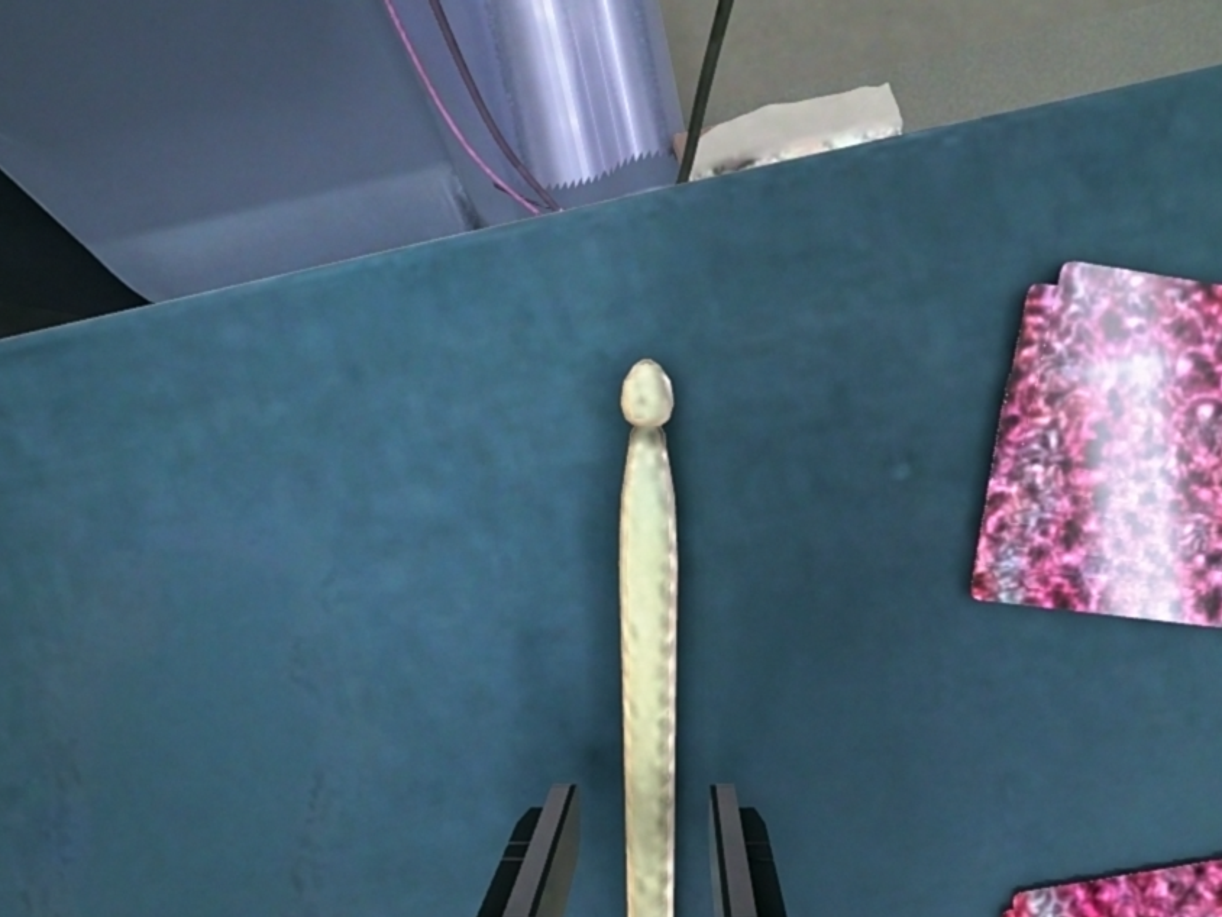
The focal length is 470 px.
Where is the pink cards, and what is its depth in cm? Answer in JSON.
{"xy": [1122, 403], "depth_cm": 13.3}
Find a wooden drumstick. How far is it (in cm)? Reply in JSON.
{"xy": [652, 798], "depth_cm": 13.0}
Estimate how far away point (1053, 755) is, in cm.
14.6
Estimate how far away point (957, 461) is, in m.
0.138
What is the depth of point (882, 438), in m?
0.137
